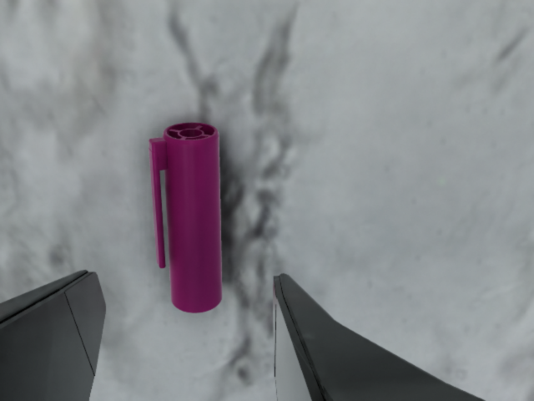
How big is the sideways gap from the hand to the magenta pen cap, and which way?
Left by 4mm.
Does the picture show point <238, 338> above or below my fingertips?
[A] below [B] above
A
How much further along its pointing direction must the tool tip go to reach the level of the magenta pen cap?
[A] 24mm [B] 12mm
A
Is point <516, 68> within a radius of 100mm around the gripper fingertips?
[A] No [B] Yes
B
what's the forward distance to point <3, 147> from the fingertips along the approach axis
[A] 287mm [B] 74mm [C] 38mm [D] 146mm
C
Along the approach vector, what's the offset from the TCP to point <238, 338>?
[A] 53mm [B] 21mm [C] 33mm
B
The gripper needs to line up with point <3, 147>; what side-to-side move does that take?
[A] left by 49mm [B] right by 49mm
A
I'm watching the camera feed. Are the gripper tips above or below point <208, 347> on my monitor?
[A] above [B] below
A
